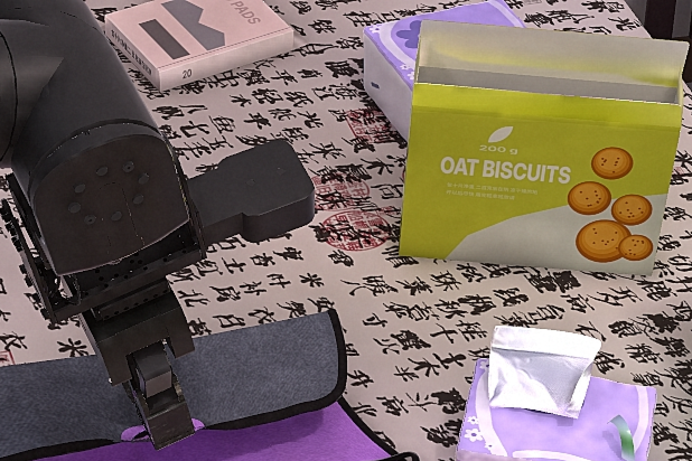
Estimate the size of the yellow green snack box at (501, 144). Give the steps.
Actual size ≈ 19.6 cm
Edge pixels: (407, 137), (675, 159)
Size in pixels = √((675 - 407)² + (159 - 137)²) = 269 px
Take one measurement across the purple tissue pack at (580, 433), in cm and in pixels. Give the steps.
Actual size ≈ 12.7 cm
Edge pixels: (464, 414), (650, 445)
Size in pixels = √((650 - 464)² + (445 - 414)²) = 189 px
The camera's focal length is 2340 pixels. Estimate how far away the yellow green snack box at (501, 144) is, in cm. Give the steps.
Distance = focal length × actual size / size in pixels = 2340 × 19.6 / 269 = 170.5 cm
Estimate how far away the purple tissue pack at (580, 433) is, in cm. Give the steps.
Distance = focal length × actual size / size in pixels = 2340 × 12.7 / 189 = 157.2 cm
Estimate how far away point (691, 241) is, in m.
1.831
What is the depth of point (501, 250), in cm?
177.8
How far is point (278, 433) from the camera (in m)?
1.622
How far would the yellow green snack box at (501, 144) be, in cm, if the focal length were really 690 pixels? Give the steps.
Distance = focal length × actual size / size in pixels = 690 × 19.6 / 269 = 50.3 cm
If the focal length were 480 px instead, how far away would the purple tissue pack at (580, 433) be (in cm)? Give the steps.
Distance = focal length × actual size / size in pixels = 480 × 12.7 / 189 = 32.3 cm
